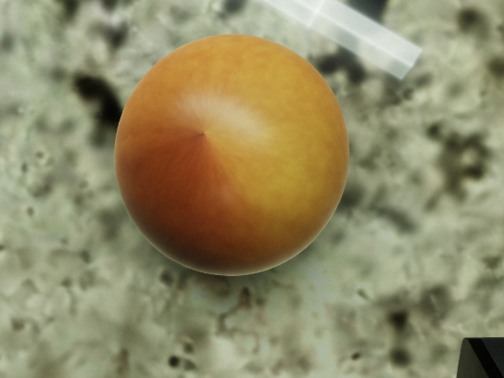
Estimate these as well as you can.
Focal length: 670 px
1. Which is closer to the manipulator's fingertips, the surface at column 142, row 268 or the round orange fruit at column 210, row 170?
the round orange fruit at column 210, row 170
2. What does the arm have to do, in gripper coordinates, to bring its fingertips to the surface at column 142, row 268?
left 2.1 centimetres, then down 2.5 centimetres, then forward 6.2 centimetres
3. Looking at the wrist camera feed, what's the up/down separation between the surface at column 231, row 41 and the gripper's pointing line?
up 4.6 centimetres
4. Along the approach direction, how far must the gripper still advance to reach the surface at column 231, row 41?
~5.2 centimetres
